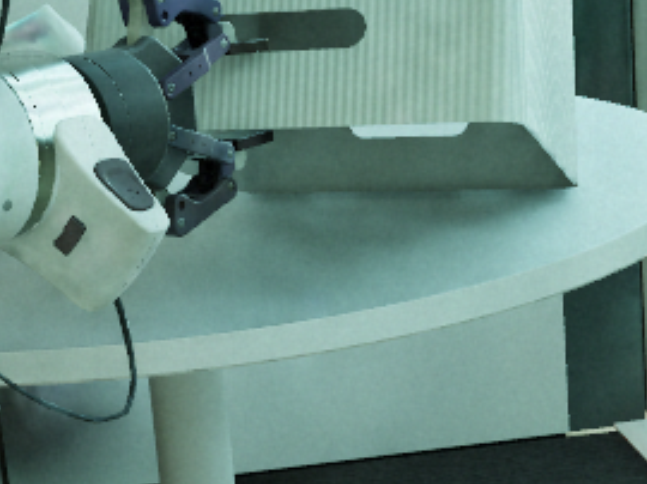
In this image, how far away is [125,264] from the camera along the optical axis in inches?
25.06

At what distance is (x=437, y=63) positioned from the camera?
790 millimetres

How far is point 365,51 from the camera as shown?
80.2cm

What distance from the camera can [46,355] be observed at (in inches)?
33.27

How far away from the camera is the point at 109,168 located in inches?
24.90

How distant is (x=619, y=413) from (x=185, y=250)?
161.5 centimetres

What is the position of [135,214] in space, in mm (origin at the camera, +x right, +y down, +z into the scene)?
(-86, -13, 625)

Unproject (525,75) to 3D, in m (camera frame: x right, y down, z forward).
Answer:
(0.115, -0.095, 0.793)

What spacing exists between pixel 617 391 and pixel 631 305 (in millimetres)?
158

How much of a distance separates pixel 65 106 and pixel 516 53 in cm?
27.8

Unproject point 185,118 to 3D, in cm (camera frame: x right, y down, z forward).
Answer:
(-7.5, -6.8, 75.2)

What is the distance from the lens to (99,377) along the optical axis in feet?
2.79

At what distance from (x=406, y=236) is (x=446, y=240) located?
35 millimetres

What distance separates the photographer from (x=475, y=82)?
2.570ft

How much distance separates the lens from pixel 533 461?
94.35 inches

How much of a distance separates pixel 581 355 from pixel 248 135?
175.1cm

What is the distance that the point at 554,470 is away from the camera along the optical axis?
235.5 centimetres
